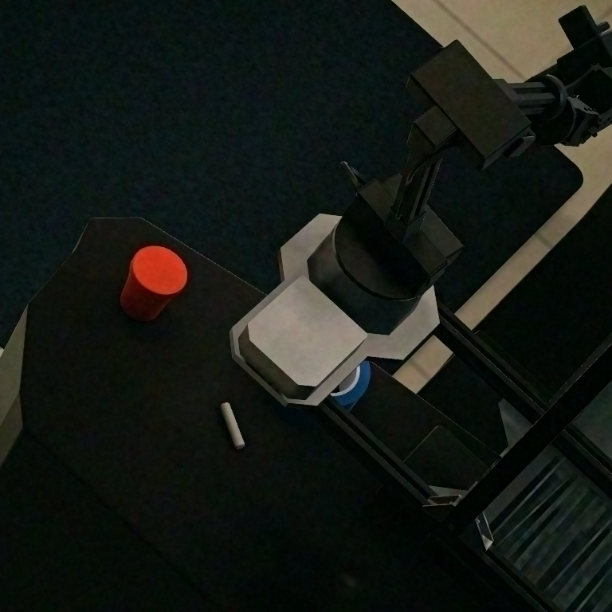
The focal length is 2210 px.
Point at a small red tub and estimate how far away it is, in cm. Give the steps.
Pixel: (159, 273)
Opposite edges: (122, 308), (176, 254)
Size in the image = √((176 - 122)² + (308 - 254)²) = 76 px
Actual size ≈ 7.9 cm
Distance from the camera = focal length × actual size / size in the image = 2210 × 7.9 / 76 = 229.7 cm
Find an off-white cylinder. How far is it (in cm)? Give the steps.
Pixel: (226, 409)
Opposite edges: (223, 403), (240, 448)
Size in the image = √((240 - 223)² + (448 - 403)²) = 48 px
Actual size ≈ 4.9 cm
Distance from the camera = focal length × actual size / size in the image = 2210 × 4.9 / 48 = 225.6 cm
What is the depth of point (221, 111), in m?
3.157
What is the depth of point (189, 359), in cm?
221.6
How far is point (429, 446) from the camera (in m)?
2.208
